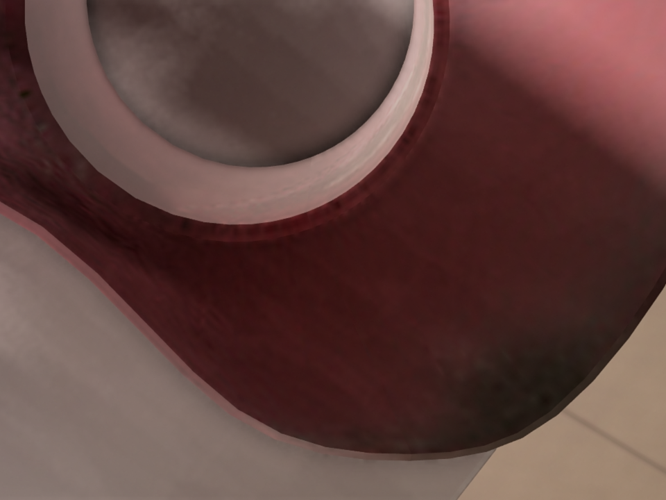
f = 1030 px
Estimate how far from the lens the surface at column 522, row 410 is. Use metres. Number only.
0.118
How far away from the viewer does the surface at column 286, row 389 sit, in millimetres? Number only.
117
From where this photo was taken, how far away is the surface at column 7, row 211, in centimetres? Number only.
11.2
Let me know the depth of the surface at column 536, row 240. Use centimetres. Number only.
11.2
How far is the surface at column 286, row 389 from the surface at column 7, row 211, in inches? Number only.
1.4
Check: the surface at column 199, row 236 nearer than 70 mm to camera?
No.
